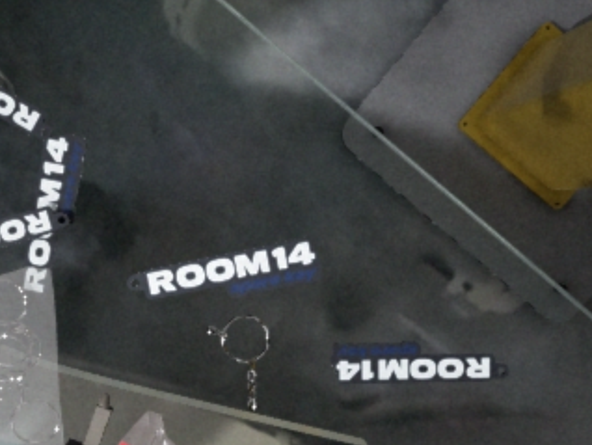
(1) distance from pixel <75, 148> to the black keychain tag at <188, 276> in cm?
Solution: around 8.7cm
(2) Which lies at a shorter distance from the camera: the black keychain tag at <188, 276> or pixel <522, 75>?
Solution: the black keychain tag at <188, 276>
(3) Which one is farther, camera-wise: pixel <544, 120> or pixel <378, 32>?
Solution: pixel <378, 32>
(4) which is deeper pixel <75, 148> or pixel <412, 23>
Solution: pixel <412, 23>
(5) How far off is pixel <533, 159> from whoever took this picture in cm?
Solution: around 109.9cm
